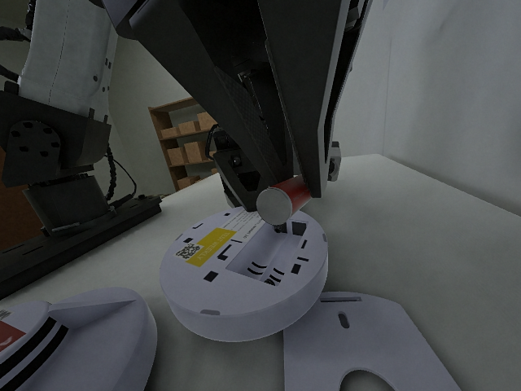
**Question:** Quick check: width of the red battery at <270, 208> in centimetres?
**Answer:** 1.4 centimetres

